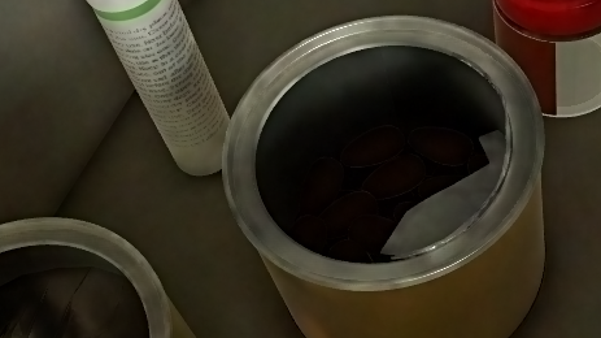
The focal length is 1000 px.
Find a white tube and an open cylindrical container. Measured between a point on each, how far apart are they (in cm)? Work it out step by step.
White tube: pixel (194, 117), depth ~ 32.0 cm
Open cylindrical container: pixel (393, 176), depth ~ 31.1 cm
Difference in the image plane ~ 6.7 cm
Depth difference = 32.0 - 31.1 = 0.9 cm
Total distance = sqrt(difference in the image plane**2 + depth difference**2) = sqrt(6.7**2 + 0.9**2) = 6.8 cm
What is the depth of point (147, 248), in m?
0.329
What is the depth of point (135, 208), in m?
0.340
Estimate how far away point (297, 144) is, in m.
0.311
